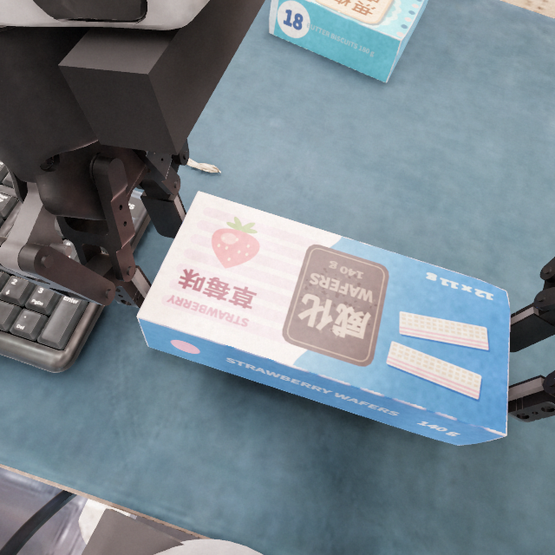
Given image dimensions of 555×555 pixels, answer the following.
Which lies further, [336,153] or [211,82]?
[336,153]

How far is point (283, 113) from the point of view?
45.1cm

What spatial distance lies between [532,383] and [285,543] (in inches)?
6.80

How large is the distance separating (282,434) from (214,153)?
0.827ft

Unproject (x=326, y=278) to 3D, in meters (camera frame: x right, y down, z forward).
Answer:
(0.030, 0.001, 0.275)

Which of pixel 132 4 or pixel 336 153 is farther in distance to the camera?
pixel 336 153

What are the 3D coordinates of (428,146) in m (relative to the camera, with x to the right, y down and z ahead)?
(0.154, -0.133, 0.459)

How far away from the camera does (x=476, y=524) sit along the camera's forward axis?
0.297m

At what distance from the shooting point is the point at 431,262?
15.40 inches

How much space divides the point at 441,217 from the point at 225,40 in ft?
1.057

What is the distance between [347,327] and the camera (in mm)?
261

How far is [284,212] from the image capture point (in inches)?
15.49

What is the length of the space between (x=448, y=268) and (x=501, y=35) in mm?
374

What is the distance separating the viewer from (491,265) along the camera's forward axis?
0.399 metres

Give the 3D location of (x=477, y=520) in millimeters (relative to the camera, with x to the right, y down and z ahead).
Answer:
(132, 161, 298)

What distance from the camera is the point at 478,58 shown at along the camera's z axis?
1.778 feet

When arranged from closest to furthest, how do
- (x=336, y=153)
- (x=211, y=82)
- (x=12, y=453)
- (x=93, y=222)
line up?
(x=211, y=82) < (x=93, y=222) < (x=12, y=453) < (x=336, y=153)

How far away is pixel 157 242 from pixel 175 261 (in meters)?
0.102

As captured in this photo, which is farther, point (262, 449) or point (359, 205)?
point (359, 205)

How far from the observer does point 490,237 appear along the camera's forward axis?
414 millimetres

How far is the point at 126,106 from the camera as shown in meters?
0.117

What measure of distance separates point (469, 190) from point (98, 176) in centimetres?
36.2

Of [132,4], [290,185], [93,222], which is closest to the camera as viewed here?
[132,4]
